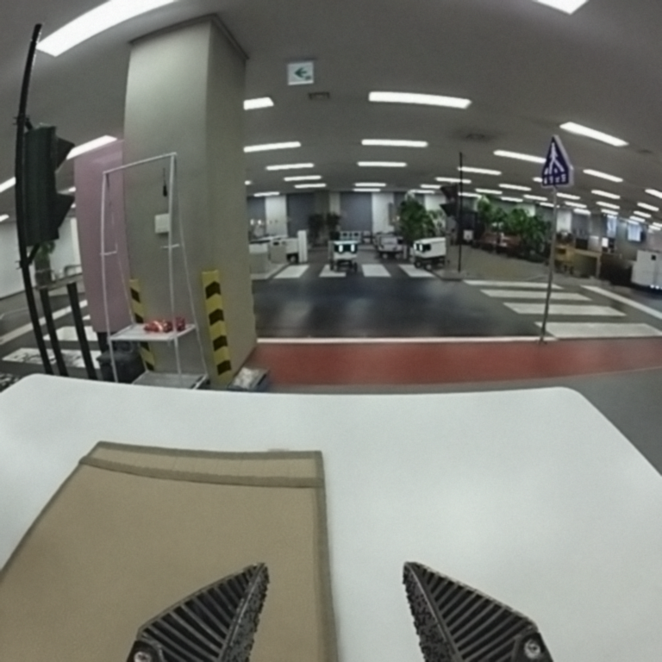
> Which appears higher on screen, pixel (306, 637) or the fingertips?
The fingertips
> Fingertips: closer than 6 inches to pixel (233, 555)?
No
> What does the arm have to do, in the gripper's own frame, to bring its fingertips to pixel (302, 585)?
1.0 inches left, 5.5 inches down, 3.2 inches forward
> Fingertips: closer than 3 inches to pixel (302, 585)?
No
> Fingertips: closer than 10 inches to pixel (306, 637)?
Yes
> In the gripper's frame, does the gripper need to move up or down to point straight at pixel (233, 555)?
Down
